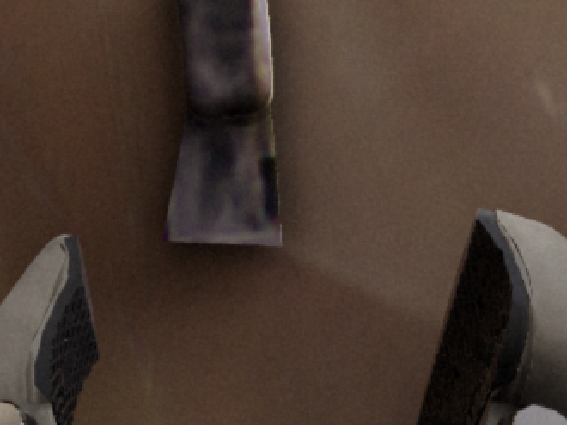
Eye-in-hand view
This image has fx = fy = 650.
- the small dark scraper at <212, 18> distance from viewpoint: 6.9 inches.
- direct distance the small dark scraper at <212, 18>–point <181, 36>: 0.4 inches.
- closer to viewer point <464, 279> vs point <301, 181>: Point <464, 279>.
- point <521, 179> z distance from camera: 6.8 inches.
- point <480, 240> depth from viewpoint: 3.9 inches.
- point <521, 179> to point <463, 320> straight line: 3.0 inches.
